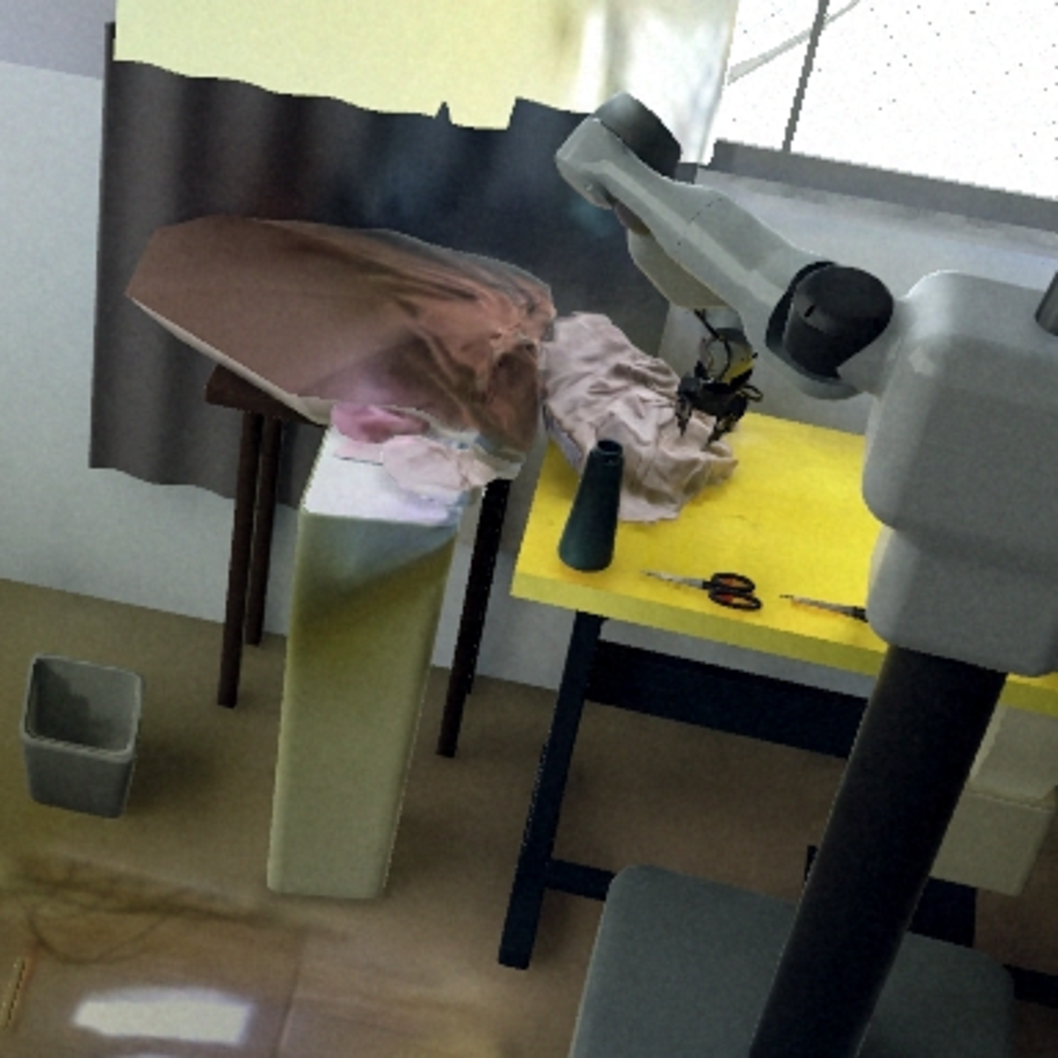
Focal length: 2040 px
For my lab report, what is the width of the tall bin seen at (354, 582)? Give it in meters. 0.20
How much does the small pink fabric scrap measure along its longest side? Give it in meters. 0.15
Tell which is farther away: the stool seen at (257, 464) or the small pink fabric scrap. stool
